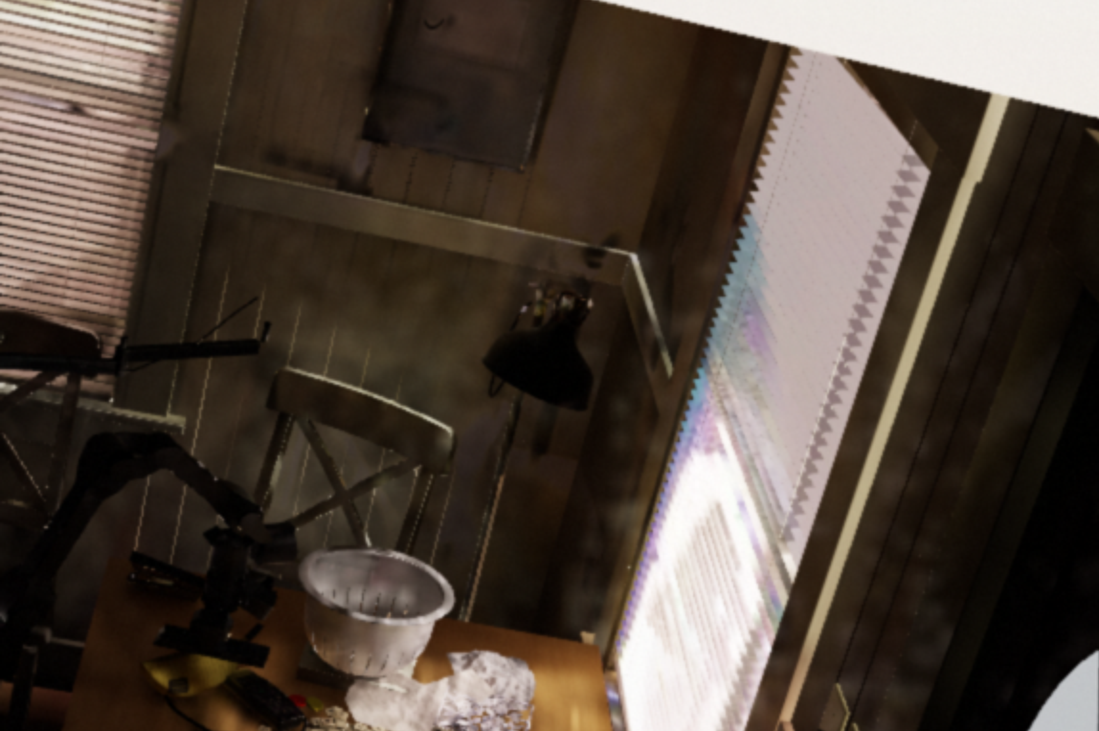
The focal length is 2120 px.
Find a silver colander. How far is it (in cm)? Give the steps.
Position in the image: (347, 643)
Endpoints: (304, 613), (447, 613)
Apparent size = 447 - 304 = 143 px
Real size ~ 23.8 cm
Distance = focal length * real size / apparent size = 2120 * 23.8 / 143 = 352.8 cm
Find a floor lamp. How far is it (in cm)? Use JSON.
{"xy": [548, 370], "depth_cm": 363.2}
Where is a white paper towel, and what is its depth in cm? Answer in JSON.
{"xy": [391, 716], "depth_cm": 351.7}
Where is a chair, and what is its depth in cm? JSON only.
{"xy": [441, 443], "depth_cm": 422.7}
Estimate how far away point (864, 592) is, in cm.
260.7
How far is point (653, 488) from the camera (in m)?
3.753
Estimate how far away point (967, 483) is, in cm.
227.1
